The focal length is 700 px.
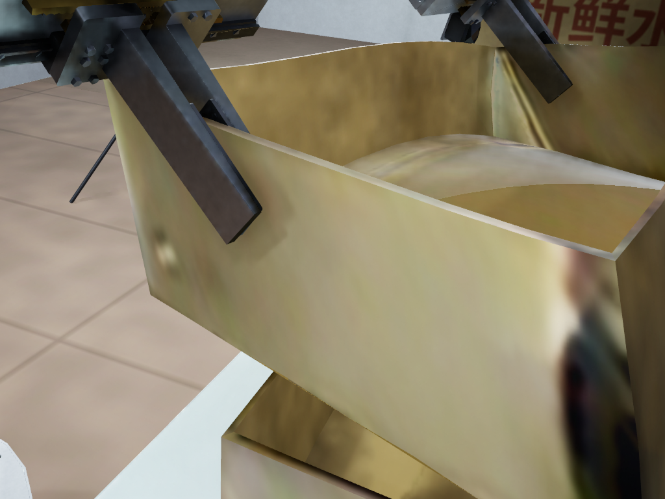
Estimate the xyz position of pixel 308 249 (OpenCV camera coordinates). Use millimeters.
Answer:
(-9, 0, 259)

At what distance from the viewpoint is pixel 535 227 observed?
0.37 metres

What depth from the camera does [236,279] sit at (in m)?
0.29

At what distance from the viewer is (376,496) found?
0.896ft

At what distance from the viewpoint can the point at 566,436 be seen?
20.5 cm

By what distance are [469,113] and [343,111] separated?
16.6cm

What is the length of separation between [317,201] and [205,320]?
95mm

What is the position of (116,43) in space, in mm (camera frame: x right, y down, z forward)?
(-85, -81, 272)

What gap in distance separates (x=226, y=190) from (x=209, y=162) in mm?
12

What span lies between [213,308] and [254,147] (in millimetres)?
81

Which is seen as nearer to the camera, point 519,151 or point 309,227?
point 309,227

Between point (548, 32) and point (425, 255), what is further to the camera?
point (548, 32)

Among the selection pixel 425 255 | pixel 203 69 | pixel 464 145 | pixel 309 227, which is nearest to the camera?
pixel 425 255

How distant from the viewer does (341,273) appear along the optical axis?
0.826ft

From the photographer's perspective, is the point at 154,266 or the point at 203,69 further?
the point at 154,266

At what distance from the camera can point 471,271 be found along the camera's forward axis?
0.21m

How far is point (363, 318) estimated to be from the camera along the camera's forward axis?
0.819 ft

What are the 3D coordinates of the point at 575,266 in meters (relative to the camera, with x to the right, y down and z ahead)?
(0.066, 0.005, 0.190)

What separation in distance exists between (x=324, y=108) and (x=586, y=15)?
483 millimetres

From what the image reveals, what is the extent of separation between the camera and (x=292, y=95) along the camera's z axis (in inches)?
16.02

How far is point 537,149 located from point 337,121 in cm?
19.1

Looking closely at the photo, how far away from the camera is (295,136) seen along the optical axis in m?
0.41

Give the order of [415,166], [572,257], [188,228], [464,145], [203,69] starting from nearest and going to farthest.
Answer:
[572,257] → [203,69] → [188,228] → [415,166] → [464,145]
